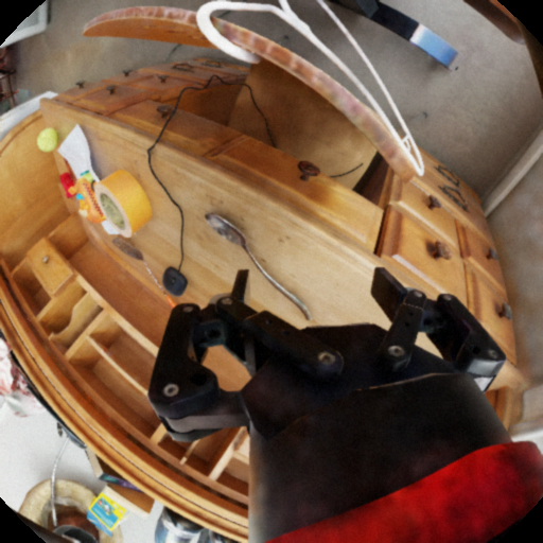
- the metal spoon seen at <217, 224> ahead of fingertips along the tool axis: 14.8 cm.
- hand lateral shift for the metal spoon seen at <217, 224>: Left by 9.3 cm.
- the tape roll seen at <125, 205> lateral side vs the fingertips: Left.
- Cam view up-or-down from the gripper axis for the tape roll seen at <125, 205>: Up.
